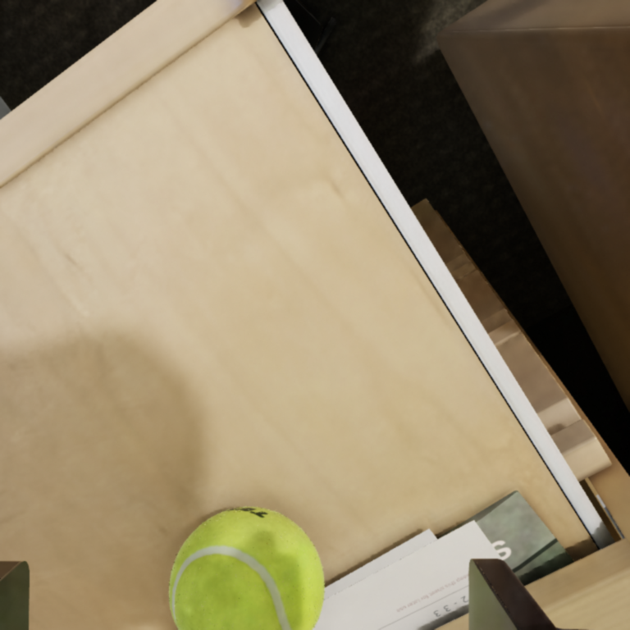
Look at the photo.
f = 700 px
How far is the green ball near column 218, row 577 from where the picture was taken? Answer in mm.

277 mm or so.

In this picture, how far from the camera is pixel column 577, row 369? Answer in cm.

Close to 107.6 cm.

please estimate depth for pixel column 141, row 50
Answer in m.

Pixel column 141, row 50 sits about 0.253 m away.

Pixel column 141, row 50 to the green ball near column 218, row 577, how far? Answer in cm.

approx 20.3 cm

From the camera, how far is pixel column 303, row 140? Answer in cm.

It's about 26.8 cm away.

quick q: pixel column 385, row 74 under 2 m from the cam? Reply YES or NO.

YES

